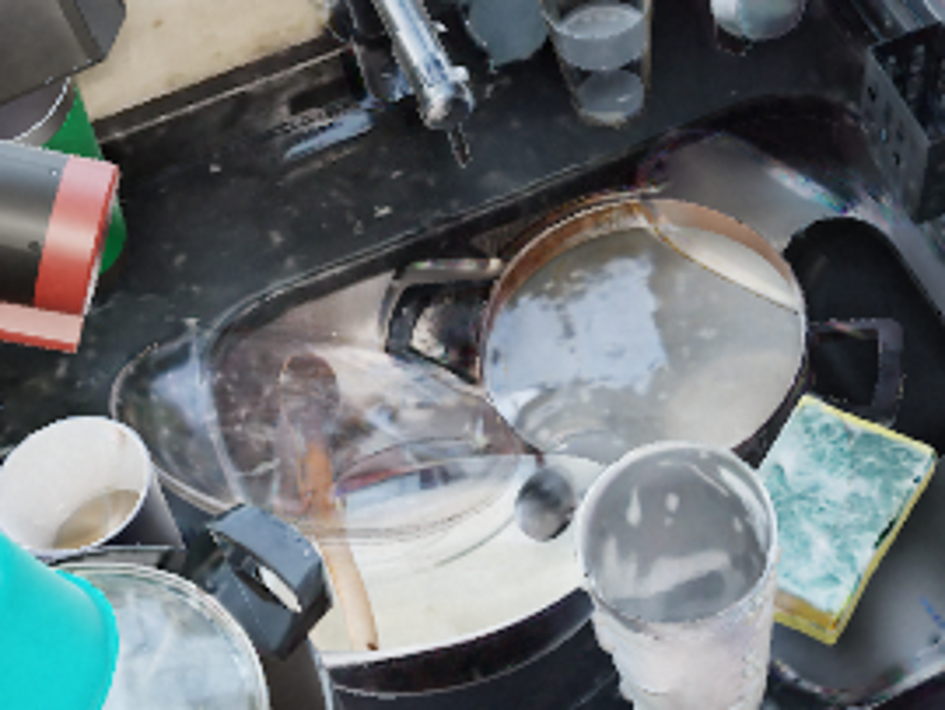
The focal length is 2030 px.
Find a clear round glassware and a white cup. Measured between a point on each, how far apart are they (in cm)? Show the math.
Clear round glassware: pixel (323, 438), depth ~ 118.5 cm
White cup: pixel (656, 575), depth ~ 101.6 cm
Difference in the image plane ~ 20.4 cm
Depth difference = 118.5 - 101.6 = 16.9 cm
Distance = sqrt(difference in the image plane**2 + depth difference**2) = sqrt(20.4**2 + 16.9**2) = 26.5 cm
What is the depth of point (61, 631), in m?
0.880
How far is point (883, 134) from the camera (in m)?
1.196
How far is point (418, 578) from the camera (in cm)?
115.2
